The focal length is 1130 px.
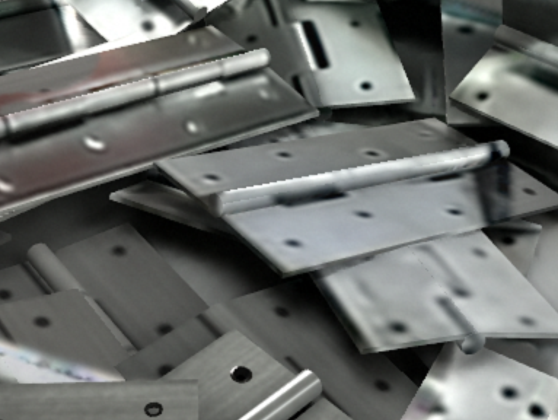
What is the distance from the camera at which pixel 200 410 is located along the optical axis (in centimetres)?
28.2

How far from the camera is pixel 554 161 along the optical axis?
416 mm

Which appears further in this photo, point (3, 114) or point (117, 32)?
point (117, 32)

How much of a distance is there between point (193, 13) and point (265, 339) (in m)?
0.165

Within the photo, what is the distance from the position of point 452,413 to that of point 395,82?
0.161 meters

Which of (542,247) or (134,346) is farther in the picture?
(542,247)

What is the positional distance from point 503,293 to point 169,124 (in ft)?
0.403

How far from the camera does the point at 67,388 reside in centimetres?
26.7

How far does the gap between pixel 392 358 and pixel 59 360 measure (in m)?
0.095

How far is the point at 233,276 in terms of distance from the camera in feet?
1.151

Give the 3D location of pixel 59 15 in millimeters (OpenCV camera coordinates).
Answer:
(-85, -75, 434)

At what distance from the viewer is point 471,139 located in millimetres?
413

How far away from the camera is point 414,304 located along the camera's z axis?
12.20 inches

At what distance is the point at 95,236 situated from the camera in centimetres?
35.4

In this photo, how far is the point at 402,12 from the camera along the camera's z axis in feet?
1.600

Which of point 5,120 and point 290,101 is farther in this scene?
point 290,101

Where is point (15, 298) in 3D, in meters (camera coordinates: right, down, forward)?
(-0.077, 0.026, 0.328)
